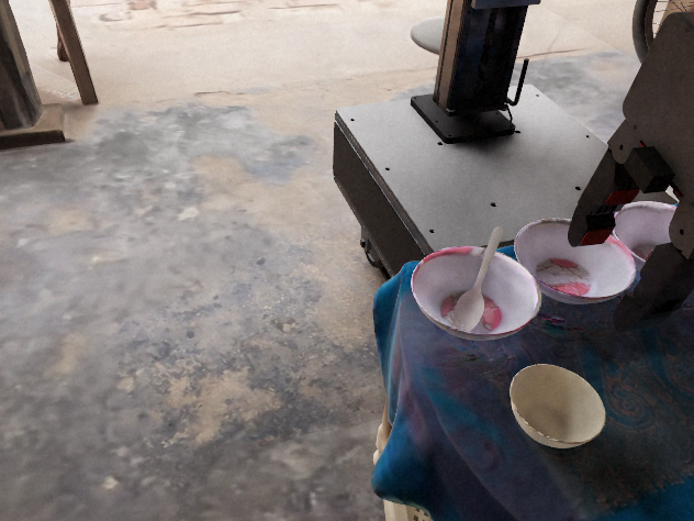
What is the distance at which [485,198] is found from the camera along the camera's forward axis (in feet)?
3.558

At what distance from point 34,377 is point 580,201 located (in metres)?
1.120

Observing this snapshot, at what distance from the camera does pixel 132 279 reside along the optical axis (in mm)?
1480

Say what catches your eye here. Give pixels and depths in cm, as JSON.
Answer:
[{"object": "cream container", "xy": [579, 408], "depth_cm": 62.4}, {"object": "spork", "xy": [467, 308], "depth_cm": 74.8}]

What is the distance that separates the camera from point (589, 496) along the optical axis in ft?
1.885

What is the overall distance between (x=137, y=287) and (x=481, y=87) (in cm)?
92.4

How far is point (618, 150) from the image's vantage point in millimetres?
623

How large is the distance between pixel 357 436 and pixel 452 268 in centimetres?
52.6

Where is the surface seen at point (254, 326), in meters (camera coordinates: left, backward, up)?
(0.214, -1.378, -0.153)

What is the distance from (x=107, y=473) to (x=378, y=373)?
558 mm

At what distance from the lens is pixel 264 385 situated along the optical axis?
125.6 centimetres

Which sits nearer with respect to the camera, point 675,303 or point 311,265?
point 675,303

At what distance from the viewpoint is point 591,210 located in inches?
26.97

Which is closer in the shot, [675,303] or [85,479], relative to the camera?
[675,303]

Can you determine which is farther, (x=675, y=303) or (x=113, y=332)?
(x=113, y=332)

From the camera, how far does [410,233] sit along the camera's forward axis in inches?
41.21

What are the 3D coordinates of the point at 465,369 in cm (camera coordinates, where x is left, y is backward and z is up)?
(-13.7, -68.5, -12.7)

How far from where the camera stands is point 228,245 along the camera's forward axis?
1.591 meters
